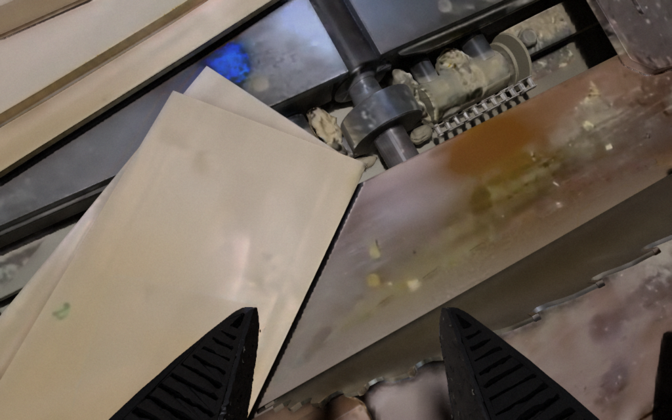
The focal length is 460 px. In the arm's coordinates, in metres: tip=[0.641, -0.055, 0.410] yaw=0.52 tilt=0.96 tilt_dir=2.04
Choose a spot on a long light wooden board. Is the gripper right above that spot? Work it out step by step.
Long light wooden board: pixel (90, 98)
Spot straight below the gripper: (312, 312)
Offset right in the picture ≈ -0.231 m
Offset up in the picture ≈ 0.213 m
Picture right, in the arm's axes = (cos(yaw), sin(yaw)) = (cos(0.52), sin(0.52)) = (0.868, 0.497)
Picture up, in the arm's axes = (-sin(yaw), cos(yaw)) = (-0.497, 0.868)
Move = offset right × picture right + offset up × picture up = -0.231 × (0.868, 0.497) + 0.213 × (-0.497, 0.868) = (-0.306, 0.070) m
Goal = tip + move = (0.641, -0.055) + (-0.306, 0.070) = (0.335, 0.015) m
Length of the move = √((-0.306)² + 0.070²) = 0.314 m
Lined up (within 0.02 m)? 0.314 ≥ 0.02, so no
